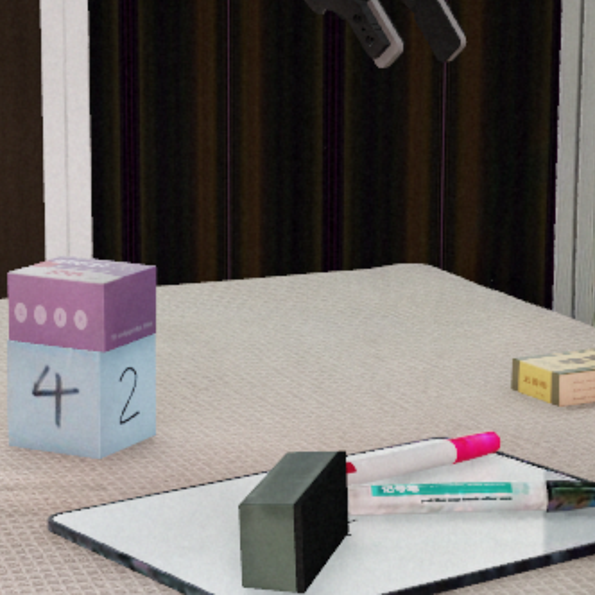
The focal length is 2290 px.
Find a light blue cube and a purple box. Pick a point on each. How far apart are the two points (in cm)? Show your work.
Light blue cube: at (104, 396), depth ≈ 143.4 cm
Purple box: at (115, 303), depth ≈ 143.0 cm
Offset across the image ≈ 5.9 cm
Depth offset = 143.4 − 143.0 = 0.4 cm
Total distance = √(offset across the image² + depth offset²) = √(5.9² + 0.4²) = 5.9 cm
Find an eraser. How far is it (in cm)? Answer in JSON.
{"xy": [282, 509], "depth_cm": 114.9}
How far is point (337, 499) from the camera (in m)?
1.227
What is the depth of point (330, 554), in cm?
121.0
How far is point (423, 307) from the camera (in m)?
1.895
